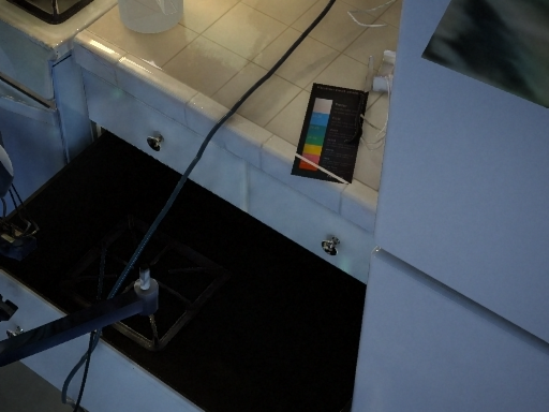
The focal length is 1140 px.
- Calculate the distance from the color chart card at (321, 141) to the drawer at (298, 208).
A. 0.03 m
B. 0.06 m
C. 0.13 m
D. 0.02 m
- C. 0.13 m
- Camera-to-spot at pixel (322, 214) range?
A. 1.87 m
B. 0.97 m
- A. 1.87 m
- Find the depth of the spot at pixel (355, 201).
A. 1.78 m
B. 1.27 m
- A. 1.78 m
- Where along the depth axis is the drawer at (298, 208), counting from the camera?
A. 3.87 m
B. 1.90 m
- B. 1.90 m
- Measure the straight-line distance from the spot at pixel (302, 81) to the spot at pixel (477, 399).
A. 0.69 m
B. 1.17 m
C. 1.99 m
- A. 0.69 m
